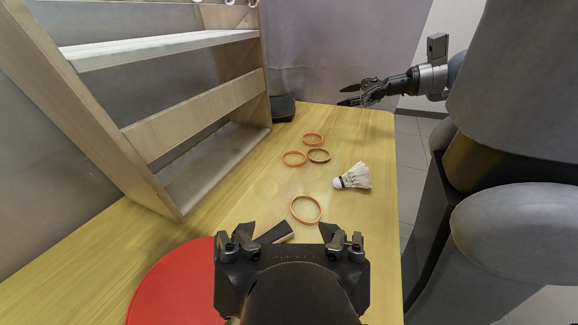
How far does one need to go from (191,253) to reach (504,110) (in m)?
0.456

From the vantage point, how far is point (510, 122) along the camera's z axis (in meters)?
0.183

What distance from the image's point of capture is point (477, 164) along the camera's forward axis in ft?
0.808

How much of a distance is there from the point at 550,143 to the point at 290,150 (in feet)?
1.413

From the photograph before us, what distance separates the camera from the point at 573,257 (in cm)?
18.3

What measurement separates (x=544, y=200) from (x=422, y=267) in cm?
29.7

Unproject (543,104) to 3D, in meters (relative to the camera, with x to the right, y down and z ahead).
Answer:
(0.232, -0.053, 0.163)

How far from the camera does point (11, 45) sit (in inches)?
7.40

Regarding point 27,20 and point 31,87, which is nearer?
point 27,20

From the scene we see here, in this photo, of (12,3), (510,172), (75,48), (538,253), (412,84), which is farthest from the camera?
(412,84)

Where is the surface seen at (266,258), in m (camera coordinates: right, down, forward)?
(-0.014, 0.059, 0.109)

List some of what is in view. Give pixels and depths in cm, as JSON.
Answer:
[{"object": "white shuttlecock", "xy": [357, 170], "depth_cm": 38.9}, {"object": "wooden rack", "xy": [75, 116], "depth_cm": 23.7}]

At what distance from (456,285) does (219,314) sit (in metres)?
0.443

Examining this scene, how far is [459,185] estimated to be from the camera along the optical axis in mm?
276

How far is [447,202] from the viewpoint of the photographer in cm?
27.7

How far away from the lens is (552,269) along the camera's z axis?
20.0 cm

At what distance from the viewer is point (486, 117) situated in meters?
0.199

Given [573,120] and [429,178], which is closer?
[573,120]
